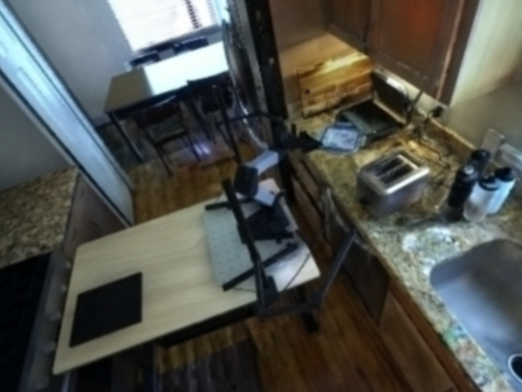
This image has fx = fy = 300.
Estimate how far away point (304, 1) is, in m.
1.590
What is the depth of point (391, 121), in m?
1.652
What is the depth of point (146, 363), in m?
1.827
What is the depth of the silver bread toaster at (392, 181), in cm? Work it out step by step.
Actual size ≈ 25.1 cm
Edges: (380, 157), (405, 207)
Apparent size = √((405 − 380)² + (207 − 157)²) = 56 px
Distance from the camera = focal length × actual size / apparent size = 300 × 25.1 / 56 = 134.5 cm
